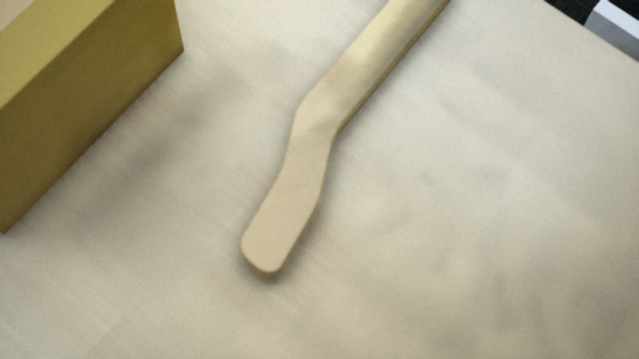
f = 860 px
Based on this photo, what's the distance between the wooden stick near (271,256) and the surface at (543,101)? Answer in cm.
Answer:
Straight line: 26.9cm.
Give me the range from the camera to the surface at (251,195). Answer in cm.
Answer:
Close to 67.6cm.
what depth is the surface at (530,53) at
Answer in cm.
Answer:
Looks like 73.9cm.
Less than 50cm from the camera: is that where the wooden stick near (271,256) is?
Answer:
No.
